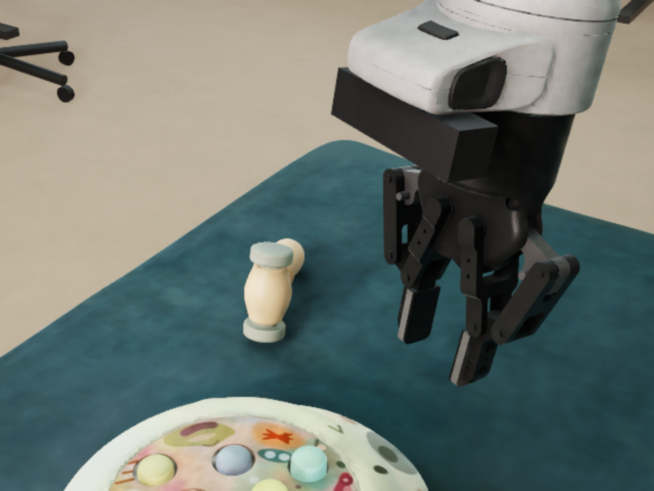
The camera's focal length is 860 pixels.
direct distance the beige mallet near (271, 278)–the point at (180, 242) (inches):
7.1
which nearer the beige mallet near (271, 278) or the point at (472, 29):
point at (472, 29)
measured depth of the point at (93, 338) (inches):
26.7
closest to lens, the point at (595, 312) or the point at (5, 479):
point at (5, 479)
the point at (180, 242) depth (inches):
31.6
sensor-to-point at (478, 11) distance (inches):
15.7
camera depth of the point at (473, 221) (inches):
18.1
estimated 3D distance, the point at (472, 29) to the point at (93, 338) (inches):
16.3
